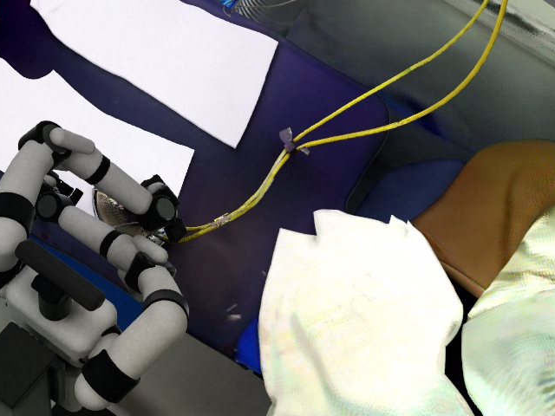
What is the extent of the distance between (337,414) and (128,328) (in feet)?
2.185

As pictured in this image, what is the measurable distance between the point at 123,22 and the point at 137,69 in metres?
0.130

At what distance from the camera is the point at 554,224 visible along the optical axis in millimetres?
3289

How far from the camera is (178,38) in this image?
3.536 metres

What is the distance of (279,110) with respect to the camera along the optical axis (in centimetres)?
350.1

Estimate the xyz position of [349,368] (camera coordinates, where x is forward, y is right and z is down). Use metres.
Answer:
(3.159, 0.155, 0.343)

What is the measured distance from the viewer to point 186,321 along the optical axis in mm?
2682

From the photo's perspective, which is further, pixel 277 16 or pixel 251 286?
pixel 277 16

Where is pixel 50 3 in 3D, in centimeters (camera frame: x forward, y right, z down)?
(352.8, -54.1, -48.7)

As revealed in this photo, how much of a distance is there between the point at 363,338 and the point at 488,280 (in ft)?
1.078

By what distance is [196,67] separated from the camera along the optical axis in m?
3.506

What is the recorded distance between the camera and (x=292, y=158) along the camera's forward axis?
3453 millimetres

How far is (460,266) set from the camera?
10.829ft

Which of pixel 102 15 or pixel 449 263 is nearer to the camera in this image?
pixel 449 263

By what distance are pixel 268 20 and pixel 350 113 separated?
0.333 m

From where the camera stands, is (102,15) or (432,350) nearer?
(432,350)

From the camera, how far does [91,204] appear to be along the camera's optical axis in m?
3.338
